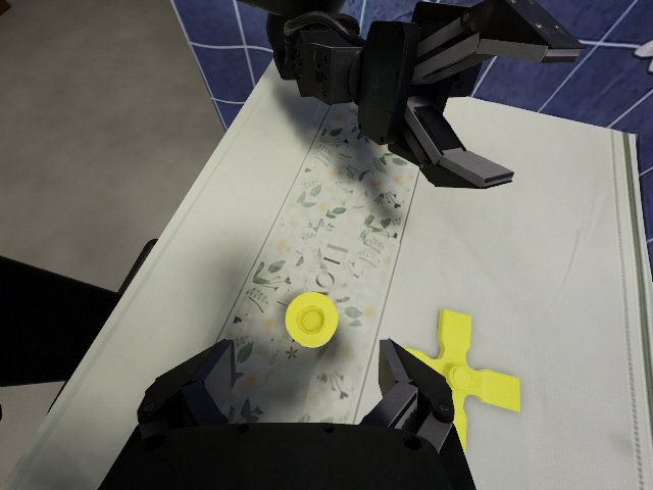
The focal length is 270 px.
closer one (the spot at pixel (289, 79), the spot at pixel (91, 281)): The spot at pixel (289, 79).
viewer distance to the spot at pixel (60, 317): 38 centimetres.
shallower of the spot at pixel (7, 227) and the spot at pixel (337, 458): The spot at pixel (337, 458).
